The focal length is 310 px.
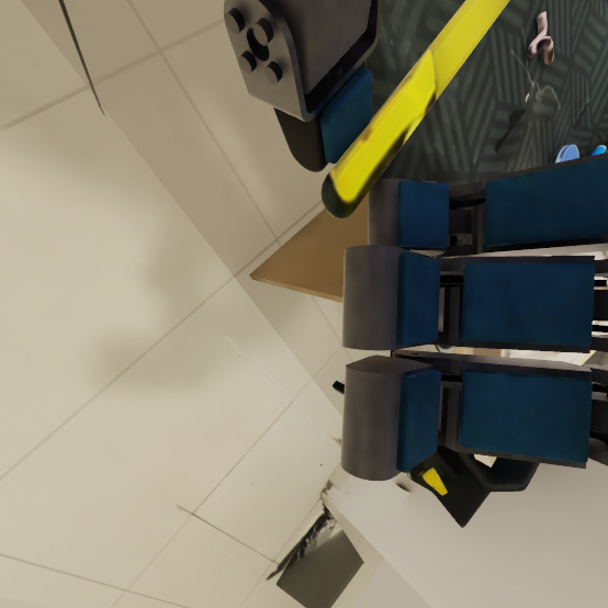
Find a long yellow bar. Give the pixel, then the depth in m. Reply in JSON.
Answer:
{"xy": [352, 172], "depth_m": 0.101}

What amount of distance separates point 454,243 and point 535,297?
0.149ft

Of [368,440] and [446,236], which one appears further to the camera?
[446,236]

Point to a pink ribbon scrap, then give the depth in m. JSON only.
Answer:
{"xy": [541, 20], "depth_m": 0.203}

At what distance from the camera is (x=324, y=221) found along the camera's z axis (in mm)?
961

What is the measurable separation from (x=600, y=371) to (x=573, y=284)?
29 millimetres

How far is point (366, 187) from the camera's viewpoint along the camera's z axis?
0.105m

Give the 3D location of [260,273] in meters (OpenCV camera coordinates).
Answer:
(-0.121, -0.085, 0.895)

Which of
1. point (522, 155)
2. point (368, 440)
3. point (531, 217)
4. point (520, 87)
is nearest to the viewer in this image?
point (368, 440)

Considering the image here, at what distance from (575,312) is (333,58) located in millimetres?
90

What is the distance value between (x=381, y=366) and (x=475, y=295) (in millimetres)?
34

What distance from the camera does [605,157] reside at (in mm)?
89

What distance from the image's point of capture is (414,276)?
7.3 centimetres

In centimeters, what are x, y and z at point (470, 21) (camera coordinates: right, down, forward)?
(6.4, -10.8, 12.1)

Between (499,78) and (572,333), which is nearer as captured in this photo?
(572,333)

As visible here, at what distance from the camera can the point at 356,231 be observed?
79.9cm

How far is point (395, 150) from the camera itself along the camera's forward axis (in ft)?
0.363

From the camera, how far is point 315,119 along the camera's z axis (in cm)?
8.6

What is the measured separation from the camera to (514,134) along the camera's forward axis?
21.9 centimetres
